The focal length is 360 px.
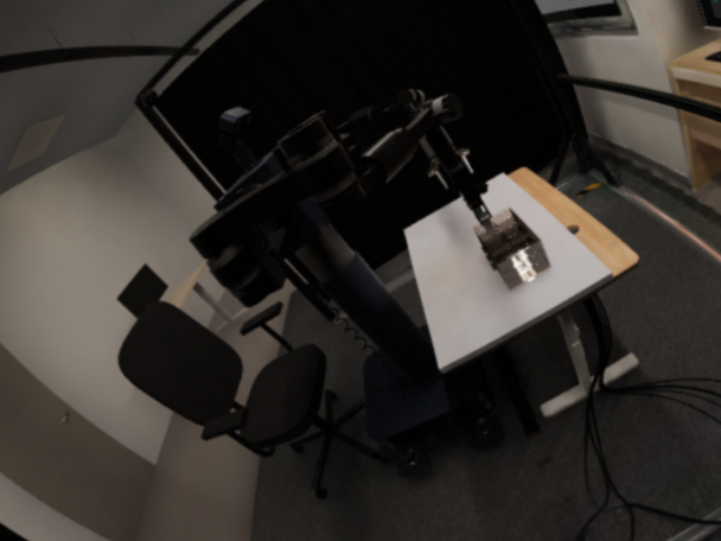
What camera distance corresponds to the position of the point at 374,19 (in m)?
1.834

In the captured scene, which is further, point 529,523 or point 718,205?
point 718,205

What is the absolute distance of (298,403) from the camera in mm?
1344

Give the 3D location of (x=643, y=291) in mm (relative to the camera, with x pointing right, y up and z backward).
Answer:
(1206, -76, -1210)

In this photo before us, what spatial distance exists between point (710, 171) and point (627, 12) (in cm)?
97.8

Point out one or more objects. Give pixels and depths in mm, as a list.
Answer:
- swivel chair [150,351]: 1318 mm
- clear plastic organizer [510,259]: 840 mm

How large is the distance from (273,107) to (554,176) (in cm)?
185.6

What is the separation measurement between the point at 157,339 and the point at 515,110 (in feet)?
8.223

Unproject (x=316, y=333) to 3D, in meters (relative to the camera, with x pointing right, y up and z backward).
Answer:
(-0.334, -0.469, -2.648)

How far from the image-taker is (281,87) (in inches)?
81.21

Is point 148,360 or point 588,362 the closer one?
point 588,362

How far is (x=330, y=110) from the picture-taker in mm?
2156

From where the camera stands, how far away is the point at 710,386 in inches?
29.85

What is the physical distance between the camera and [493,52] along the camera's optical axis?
1937mm

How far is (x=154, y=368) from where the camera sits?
1293 millimetres

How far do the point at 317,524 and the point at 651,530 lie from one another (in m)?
1.380

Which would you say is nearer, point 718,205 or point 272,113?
point 718,205

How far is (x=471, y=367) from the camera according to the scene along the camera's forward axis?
1232 millimetres
